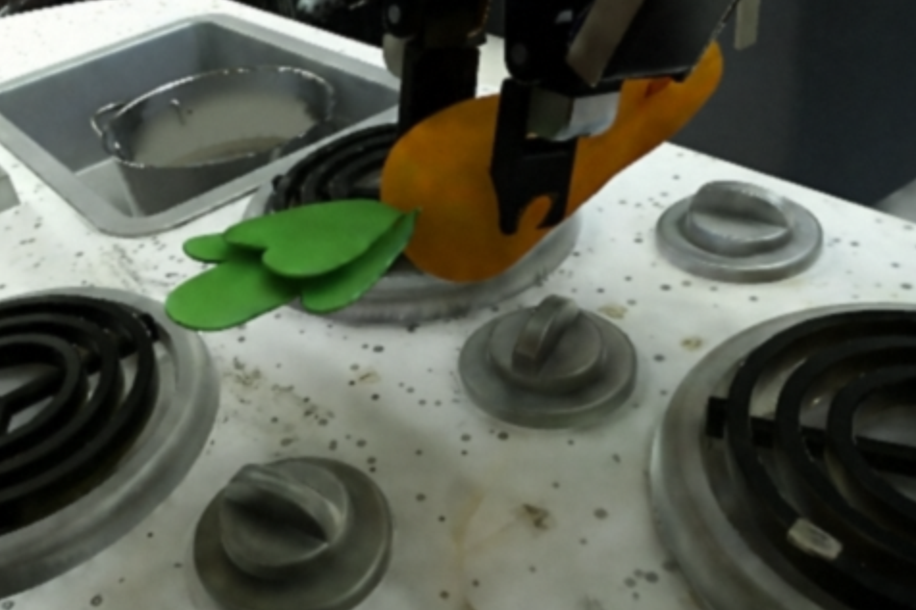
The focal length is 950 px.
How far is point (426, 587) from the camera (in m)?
0.230
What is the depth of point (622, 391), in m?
0.272
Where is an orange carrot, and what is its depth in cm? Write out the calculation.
Position in the image: (455, 239)
Edges: (416, 125), (492, 277)
Span in pixels = √((492 - 416)² + (277 - 125)²) = 170 px
Physical span ≈ 4.3 cm
Depth = focal length × physical span / span in pixels = 950 × 4.3 / 170 = 24.0 cm
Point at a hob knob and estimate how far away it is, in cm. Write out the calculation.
Position in the image: (549, 339)
Edges: (494, 374), (598, 325)
Span in pixels = √((598 - 494)² + (374 - 325)²) = 115 px
Physical span ≈ 3.5 cm
Depth = focal length × physical span / span in pixels = 950 × 3.5 / 115 = 28.9 cm
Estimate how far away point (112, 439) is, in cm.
27.2
